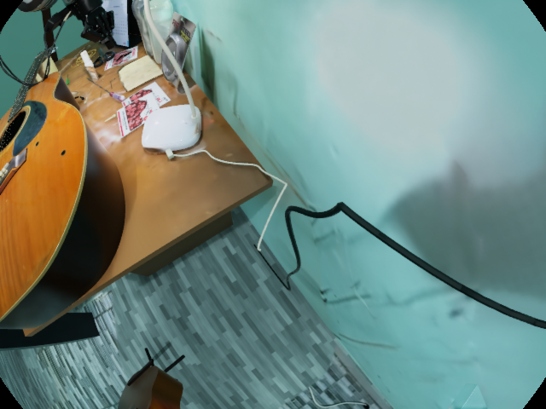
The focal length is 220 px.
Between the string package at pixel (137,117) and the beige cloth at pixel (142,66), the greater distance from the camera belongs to the beige cloth.
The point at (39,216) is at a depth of 161 mm.
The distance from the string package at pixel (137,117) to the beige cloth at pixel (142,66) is 199 mm.
